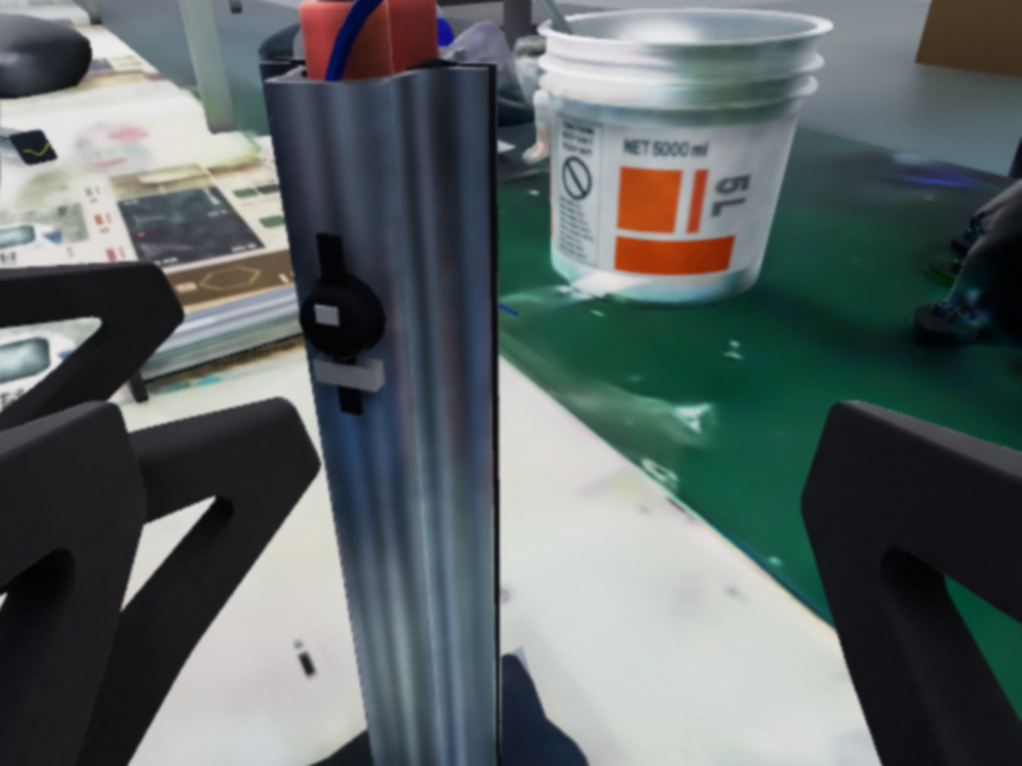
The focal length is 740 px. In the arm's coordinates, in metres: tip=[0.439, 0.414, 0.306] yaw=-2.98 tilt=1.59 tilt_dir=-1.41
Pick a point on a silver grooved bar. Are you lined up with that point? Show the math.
Silver grooved bar: at (389, 263)
Spot straight below the gripper: below the image
Gap right in the image ~ -0.012 m
Gap up in the image ~ 0.050 m
Image right, in the arm's axes = (cos(yaw), sin(yaw)) = (cos(-2.98), sin(-2.98)) = (-0.987, -0.161)
Image up, in the arm's axes = (-sin(yaw), cos(yaw)) = (0.161, -0.987)
Move = gap right * image right + gap up * image up = -0.012 * (-0.987, -0.161) + 0.050 * (0.161, -0.987) = (0.020, -0.047) m
Goal = tip + move = (0.439, 0.414) + (0.020, -0.047) = (0.459, 0.367) m
Length of the move = sqrt(0.020**2 + (-0.047)**2) = 0.051 m
Lined up (within 0.02 m)? 0.051 >= 0.02, so no
